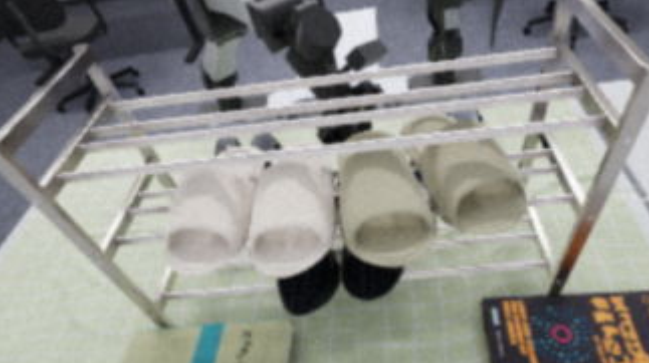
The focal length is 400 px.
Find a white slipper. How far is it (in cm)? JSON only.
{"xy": [290, 193], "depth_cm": 48.3}
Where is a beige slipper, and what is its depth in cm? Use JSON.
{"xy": [380, 209], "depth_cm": 45.9}
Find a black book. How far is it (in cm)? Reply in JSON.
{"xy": [533, 349], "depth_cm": 56.6}
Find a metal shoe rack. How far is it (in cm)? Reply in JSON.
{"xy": [1, 155], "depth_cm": 40.8}
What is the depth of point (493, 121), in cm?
96.8
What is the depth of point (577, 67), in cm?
47.3
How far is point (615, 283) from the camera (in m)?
0.649
